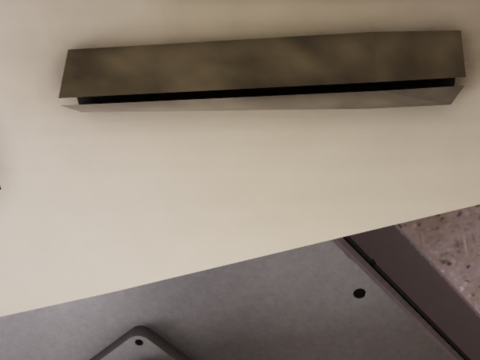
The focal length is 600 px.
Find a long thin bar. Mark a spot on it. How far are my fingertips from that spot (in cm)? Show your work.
Where the fingertips would meet: pixel (262, 116), depth ~ 8.5 cm
Long thin bar: pixel (347, 63), depth ~ 9.6 cm
Ahead = object depth - fingertip depth = 9.6 - 8.5 = 1.1 cm
Right of the fingertips ~ 1.3 cm
Down from the fingertips ~ -1.0 cm
Total distance = sqrt(ahead**2 + right**2 + down**2) = sqrt(1.1**2 + 1.3**2 + (-1.0)**2) = 2.0 cm
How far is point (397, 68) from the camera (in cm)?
9.5
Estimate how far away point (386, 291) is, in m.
0.468
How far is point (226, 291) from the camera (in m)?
0.464
